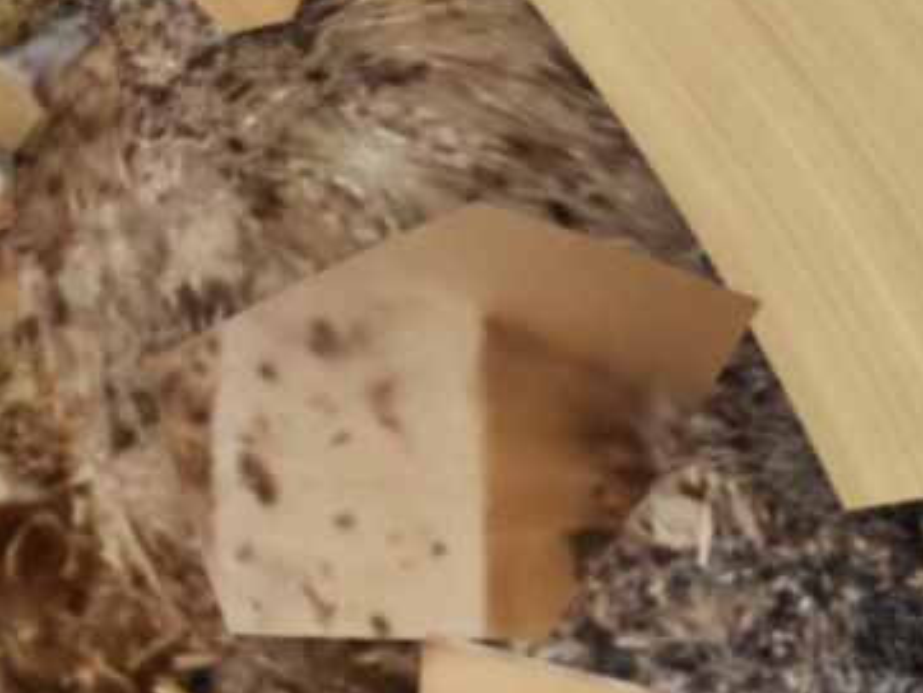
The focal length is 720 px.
**Question:** Can you estimate how wide the wooden block @ (501, 345) actually is? Tell me briefly.
**Answer:** The real width of the wooden block @ (501, 345) is roughly 16.3 cm.

